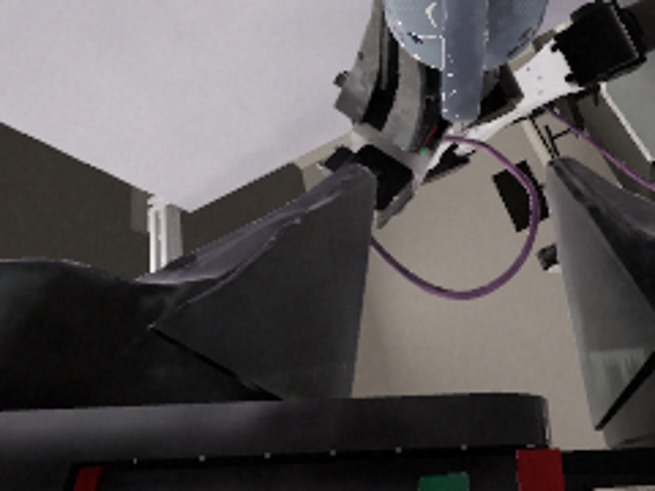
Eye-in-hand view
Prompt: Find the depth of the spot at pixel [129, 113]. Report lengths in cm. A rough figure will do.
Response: 89

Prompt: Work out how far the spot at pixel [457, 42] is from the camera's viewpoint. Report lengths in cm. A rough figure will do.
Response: 13

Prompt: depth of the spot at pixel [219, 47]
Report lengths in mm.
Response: 789

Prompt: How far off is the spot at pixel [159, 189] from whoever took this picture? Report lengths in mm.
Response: 1071

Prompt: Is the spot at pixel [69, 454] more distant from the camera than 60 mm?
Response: no

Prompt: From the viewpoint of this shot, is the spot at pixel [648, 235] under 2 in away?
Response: no

